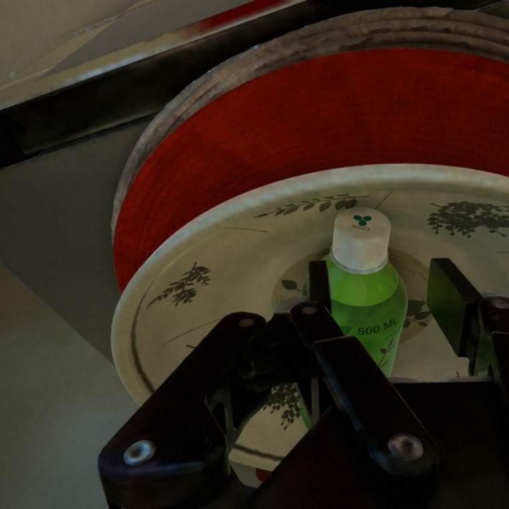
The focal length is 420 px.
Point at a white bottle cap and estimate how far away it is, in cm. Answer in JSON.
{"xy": [362, 242], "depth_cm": 21.2}
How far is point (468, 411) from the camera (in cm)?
8.8
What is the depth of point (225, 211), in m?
0.18
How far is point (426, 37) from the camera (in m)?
0.20
